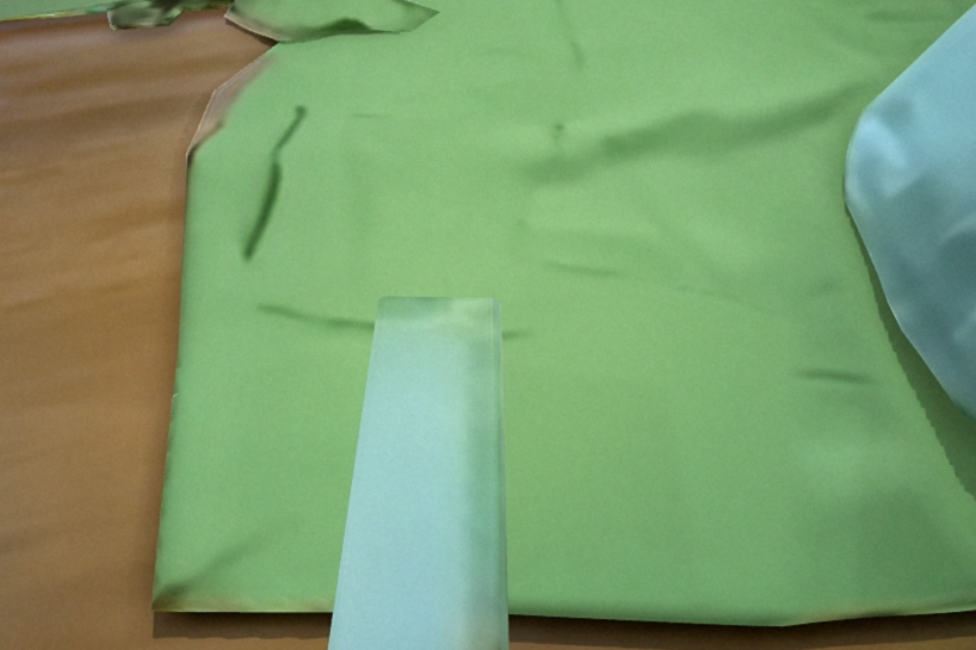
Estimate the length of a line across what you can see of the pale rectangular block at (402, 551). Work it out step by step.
Real size ≈ 3.1 cm
Edges: (342, 551), (506, 551)
Size in the image = 506 − 342 = 164 px
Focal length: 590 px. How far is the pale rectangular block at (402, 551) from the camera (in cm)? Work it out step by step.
Distance from the camera = focal length × real size / size in the image = 590 × 3.1 / 164 = 11.2 cm
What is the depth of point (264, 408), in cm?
15.6
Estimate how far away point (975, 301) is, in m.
0.144
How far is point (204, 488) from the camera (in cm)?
14.4
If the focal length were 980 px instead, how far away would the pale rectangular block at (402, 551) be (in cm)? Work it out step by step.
Distance from the camera = focal length × real size / size in the image = 980 × 3.1 / 164 = 18.5 cm
